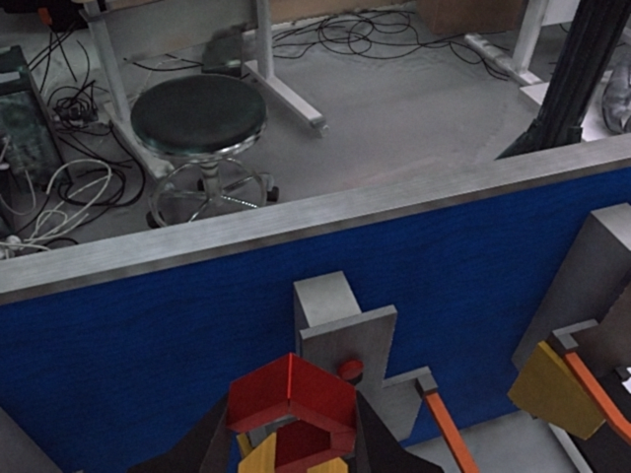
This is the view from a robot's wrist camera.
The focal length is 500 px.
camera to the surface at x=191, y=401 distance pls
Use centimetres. 25.4 cm, roughly.
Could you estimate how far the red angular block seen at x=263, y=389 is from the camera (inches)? About 4.0 in from the camera.
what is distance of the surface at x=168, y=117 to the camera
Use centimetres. It's about 114.6 cm away.
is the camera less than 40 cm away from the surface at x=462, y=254 Yes
